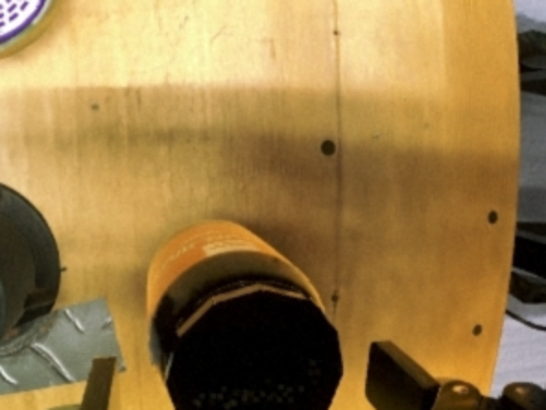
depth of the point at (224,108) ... 11 inches
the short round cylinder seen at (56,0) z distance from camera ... 9 inches
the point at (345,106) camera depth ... 11 inches
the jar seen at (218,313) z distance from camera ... 6 inches
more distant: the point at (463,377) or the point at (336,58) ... The point at (463,377)
